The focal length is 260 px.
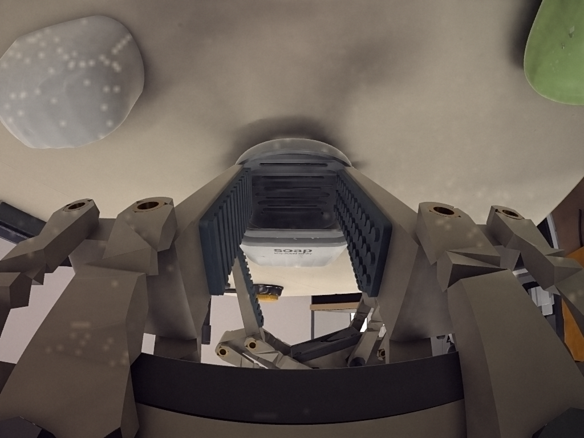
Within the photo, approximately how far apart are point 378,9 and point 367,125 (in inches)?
2.09

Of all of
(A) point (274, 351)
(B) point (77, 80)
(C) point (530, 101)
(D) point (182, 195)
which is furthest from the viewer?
(D) point (182, 195)

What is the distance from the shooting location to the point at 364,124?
0.103 metres

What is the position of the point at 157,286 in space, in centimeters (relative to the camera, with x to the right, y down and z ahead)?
(-2.4, 1.2, 4.1)

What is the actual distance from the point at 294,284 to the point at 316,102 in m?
0.477

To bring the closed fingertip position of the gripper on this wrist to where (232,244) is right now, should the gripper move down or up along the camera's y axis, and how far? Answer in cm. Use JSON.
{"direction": "down", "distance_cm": 1.8}

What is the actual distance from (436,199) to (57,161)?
25.7 cm

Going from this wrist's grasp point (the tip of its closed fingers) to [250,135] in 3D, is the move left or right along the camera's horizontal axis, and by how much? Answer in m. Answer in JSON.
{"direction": "left", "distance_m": 0.019}

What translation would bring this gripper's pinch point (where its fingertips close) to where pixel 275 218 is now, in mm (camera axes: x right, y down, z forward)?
(-12, 10, 80)

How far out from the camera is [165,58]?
7.0cm

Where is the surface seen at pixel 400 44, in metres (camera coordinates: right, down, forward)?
(0.034, -0.055, 0.065)

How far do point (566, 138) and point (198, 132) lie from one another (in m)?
0.199

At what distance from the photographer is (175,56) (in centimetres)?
7.0

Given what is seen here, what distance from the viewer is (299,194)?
148 mm

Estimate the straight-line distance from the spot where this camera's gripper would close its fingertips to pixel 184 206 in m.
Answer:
0.054

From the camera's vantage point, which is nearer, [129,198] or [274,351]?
[274,351]

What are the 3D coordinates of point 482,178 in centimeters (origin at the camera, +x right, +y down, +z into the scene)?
(12.1, -2.6, 13.4)

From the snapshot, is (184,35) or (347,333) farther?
(347,333)

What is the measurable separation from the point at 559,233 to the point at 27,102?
2.657 feet

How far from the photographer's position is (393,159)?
0.126m

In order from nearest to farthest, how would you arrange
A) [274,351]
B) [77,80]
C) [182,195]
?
[77,80]
[274,351]
[182,195]

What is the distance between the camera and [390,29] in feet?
0.200

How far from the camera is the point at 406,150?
0.117 meters

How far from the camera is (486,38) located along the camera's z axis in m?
0.054

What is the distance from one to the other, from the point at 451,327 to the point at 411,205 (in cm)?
14.2

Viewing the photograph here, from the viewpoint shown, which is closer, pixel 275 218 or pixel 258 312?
pixel 258 312

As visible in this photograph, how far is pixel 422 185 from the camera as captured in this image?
148mm
